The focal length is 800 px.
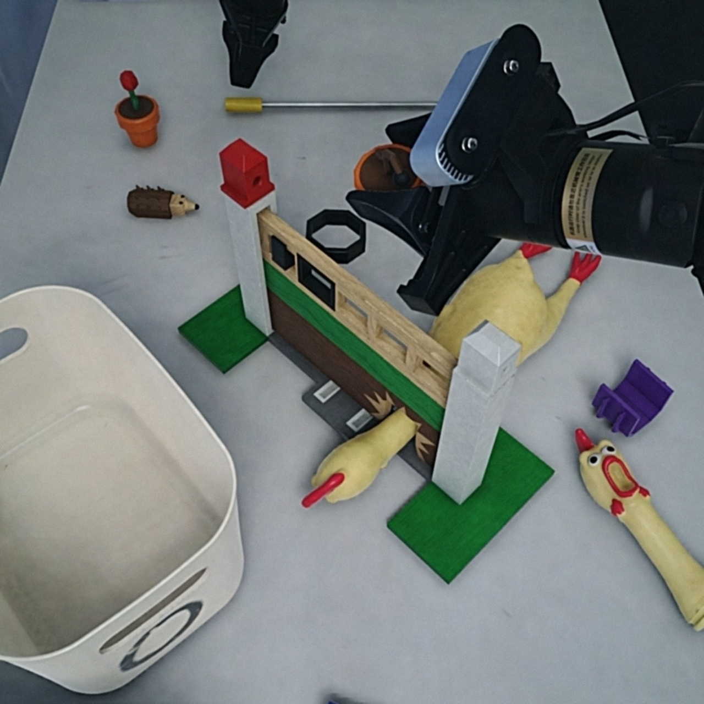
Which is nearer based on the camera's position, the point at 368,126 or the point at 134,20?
the point at 368,126

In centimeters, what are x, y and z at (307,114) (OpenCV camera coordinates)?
(-5.0, -27.0, 91.0)

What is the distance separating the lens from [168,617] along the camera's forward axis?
1.680ft

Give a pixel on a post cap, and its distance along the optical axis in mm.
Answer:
(245,169), 564 mm

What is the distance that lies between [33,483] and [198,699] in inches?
8.73

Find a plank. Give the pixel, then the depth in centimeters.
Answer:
[315, 311], 63.3 centimeters

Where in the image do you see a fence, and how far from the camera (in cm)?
(477, 489), 64.0 cm

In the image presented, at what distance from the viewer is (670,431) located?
2.232 ft

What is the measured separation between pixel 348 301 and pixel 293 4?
1.612 feet

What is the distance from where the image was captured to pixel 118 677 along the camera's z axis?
531 mm

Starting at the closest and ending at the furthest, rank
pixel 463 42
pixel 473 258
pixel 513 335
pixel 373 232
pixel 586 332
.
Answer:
1. pixel 473 258
2. pixel 513 335
3. pixel 586 332
4. pixel 373 232
5. pixel 463 42

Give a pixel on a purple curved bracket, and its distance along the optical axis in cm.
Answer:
(618, 405), 64.6 cm

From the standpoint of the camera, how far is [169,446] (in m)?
0.635

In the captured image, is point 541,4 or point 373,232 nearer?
point 373,232

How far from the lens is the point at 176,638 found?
55.7 cm

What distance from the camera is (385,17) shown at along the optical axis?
1016 mm

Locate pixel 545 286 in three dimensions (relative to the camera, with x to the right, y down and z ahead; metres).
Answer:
(0.186, -0.063, 0.769)

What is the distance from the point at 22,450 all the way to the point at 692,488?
1.808 feet

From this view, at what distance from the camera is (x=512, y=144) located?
0.378 m

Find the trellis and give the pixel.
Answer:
(331, 270)

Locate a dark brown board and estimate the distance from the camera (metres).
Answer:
(429, 441), 0.622 metres

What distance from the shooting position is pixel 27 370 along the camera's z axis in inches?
24.58

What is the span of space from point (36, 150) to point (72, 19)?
0.242 meters
